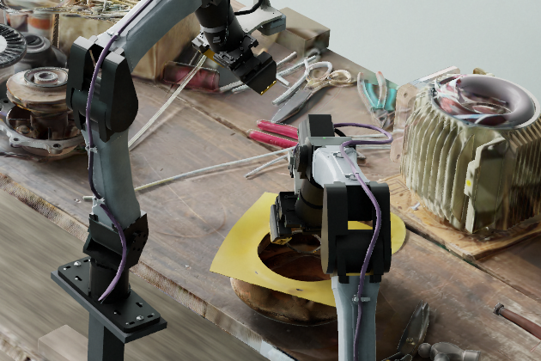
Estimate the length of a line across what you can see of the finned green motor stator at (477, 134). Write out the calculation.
Actual span ≈ 27.5 cm
Edge pixels: (462, 231), (488, 73)
Span in the image = √((488 - 462)² + (231 - 73)²) = 160 px
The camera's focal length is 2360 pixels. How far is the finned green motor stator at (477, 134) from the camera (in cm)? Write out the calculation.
Distance = focal length × actual span / span in the image = 2360 × 27.5 / 160 = 405.6 cm
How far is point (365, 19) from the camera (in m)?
5.452
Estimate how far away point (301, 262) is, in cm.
382.1
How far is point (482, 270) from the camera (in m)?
3.942
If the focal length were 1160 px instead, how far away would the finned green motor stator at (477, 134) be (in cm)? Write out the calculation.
Distance = focal length × actual span / span in the image = 1160 × 27.5 / 160 = 199.4 cm
